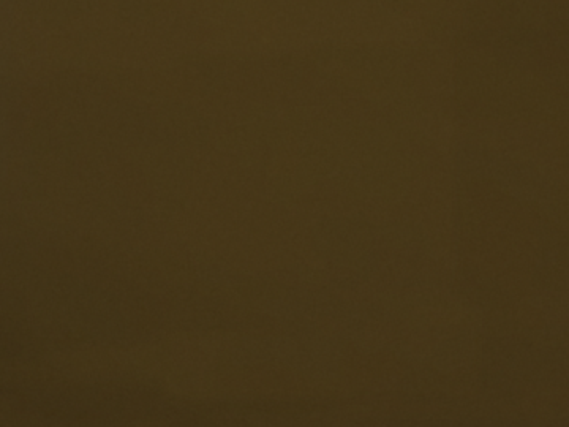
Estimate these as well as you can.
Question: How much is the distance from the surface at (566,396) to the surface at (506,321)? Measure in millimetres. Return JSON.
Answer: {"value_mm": 7}

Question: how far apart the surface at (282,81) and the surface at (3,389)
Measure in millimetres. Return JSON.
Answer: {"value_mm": 32}

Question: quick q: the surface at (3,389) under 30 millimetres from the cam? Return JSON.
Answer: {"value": false}

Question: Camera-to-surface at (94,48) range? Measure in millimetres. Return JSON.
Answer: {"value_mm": 80}

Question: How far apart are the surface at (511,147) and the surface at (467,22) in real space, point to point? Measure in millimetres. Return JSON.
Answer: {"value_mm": 10}

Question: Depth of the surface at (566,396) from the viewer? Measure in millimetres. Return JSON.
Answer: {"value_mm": 80}

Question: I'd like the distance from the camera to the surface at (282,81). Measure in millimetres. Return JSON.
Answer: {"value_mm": 80}

